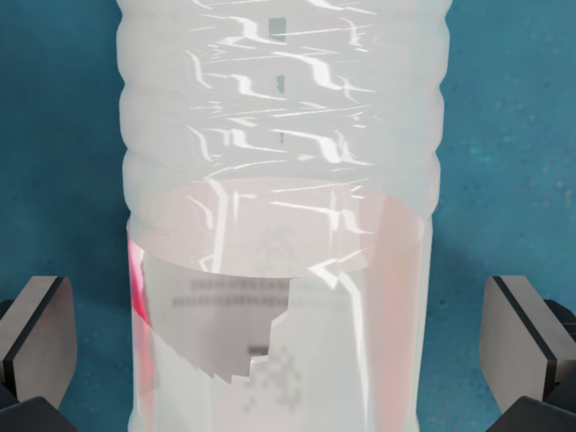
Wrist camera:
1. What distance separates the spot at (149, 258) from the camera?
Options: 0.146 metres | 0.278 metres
0.146 metres
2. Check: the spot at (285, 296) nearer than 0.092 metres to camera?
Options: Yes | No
No
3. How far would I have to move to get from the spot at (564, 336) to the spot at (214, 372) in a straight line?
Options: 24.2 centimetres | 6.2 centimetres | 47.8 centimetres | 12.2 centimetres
6.2 centimetres
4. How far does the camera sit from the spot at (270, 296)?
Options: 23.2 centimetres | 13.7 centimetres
13.7 centimetres
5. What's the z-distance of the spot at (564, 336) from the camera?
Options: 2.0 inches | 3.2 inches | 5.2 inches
5.2 inches
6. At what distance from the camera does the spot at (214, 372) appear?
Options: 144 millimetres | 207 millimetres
144 millimetres
